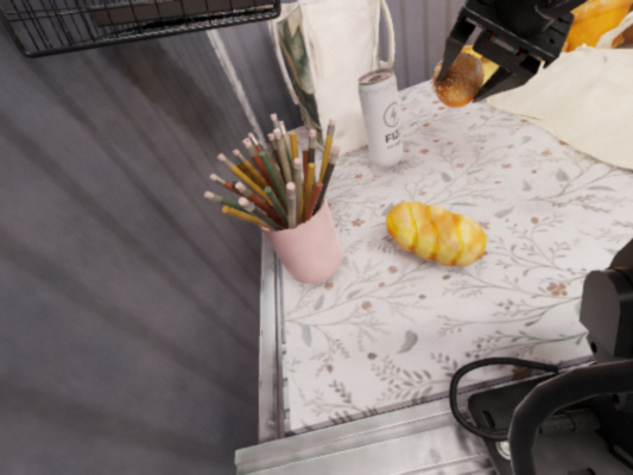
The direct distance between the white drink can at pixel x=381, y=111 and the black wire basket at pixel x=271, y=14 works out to 29.5 cm.
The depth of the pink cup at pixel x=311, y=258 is 31.5 cm.
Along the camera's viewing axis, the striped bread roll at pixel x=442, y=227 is 28.8 cm out.
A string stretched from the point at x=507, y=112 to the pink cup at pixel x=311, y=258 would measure 48.3 cm.
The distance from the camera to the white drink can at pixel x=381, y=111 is 41.4 cm.
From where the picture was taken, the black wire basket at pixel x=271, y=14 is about 15.6 cm away.
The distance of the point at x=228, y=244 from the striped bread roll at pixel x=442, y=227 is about 27.3 cm.
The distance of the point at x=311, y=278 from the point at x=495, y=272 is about 20.6 cm.
